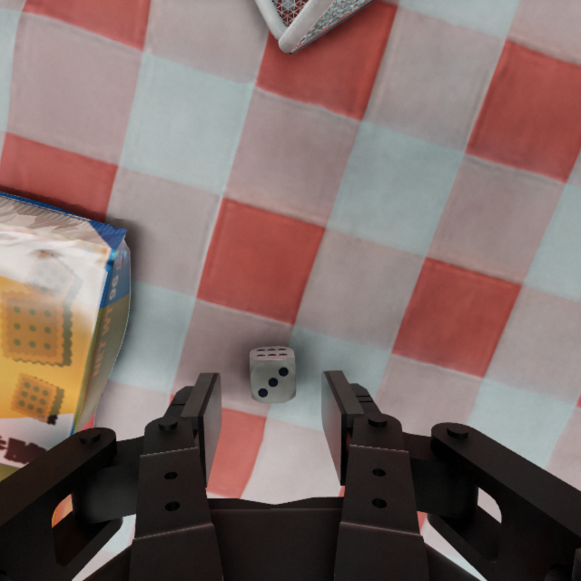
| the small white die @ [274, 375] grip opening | 17 mm |
